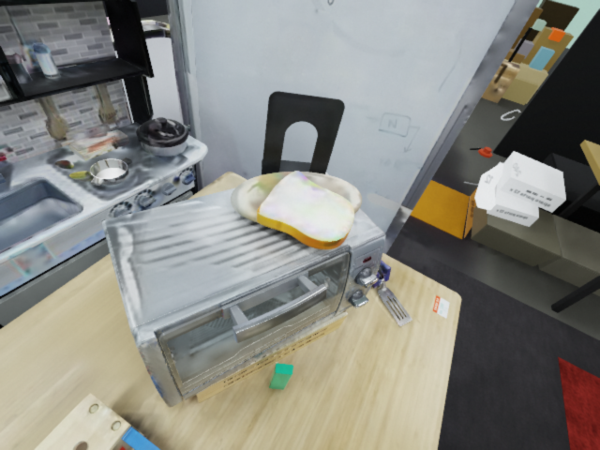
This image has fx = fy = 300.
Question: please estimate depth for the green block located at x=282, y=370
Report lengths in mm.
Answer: 473

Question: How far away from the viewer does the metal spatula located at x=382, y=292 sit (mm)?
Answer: 714

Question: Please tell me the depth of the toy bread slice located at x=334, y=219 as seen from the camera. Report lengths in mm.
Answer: 435

